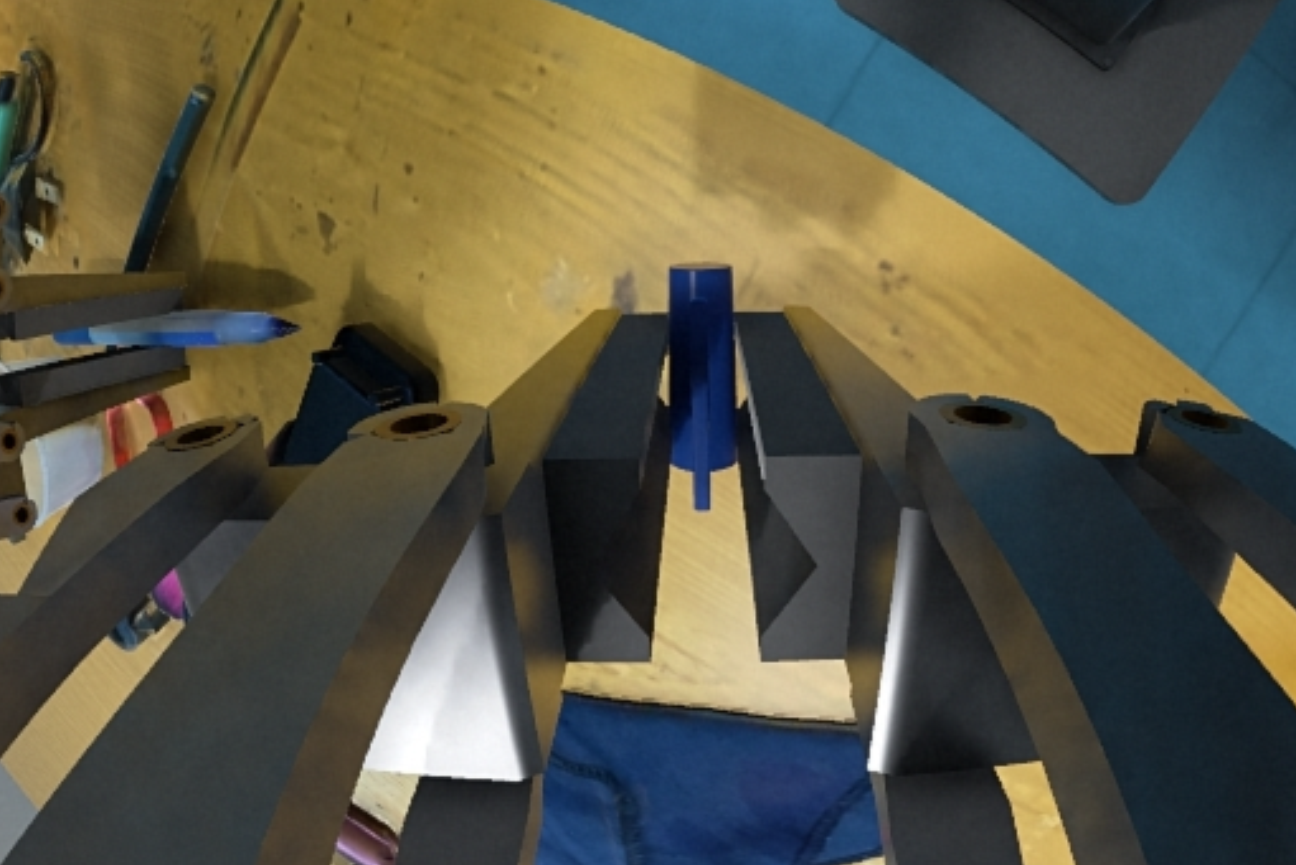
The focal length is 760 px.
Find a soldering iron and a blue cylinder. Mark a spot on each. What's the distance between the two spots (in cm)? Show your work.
Soldering iron: pixel (3, 128), depth ≈ 18.7 cm
Blue cylinder: pixel (703, 308), depth ≈ 10.2 cm
Offset in the image plane ≈ 30.8 cm
Depth offset = 18.7 − 10.2 = 8.5 cm
Straight-line distance = √(offset in the image plane² + depth offset²) = √(30.8² + 8.5²) = 32.0 cm
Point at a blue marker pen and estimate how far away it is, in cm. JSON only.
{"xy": [155, 333], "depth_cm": 17.9}
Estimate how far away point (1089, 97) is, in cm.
67.0
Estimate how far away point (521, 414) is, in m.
0.065
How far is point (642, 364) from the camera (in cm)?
8.4
